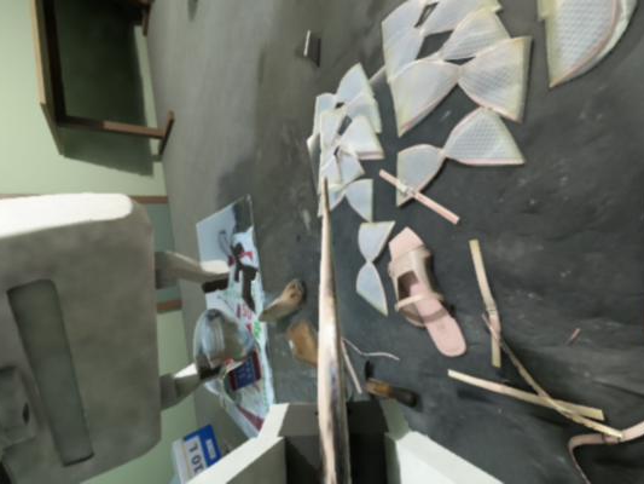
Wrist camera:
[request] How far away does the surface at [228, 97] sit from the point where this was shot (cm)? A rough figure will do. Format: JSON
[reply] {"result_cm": 121}
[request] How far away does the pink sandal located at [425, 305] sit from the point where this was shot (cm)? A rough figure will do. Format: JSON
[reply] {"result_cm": 52}
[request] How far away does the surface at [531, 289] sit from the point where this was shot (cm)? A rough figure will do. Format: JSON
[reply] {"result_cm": 40}
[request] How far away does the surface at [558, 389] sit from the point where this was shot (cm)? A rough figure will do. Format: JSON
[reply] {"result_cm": 38}
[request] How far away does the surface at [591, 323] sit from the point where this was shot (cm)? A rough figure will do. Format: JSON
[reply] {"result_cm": 35}
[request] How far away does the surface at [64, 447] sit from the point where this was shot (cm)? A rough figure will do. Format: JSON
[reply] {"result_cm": 17}
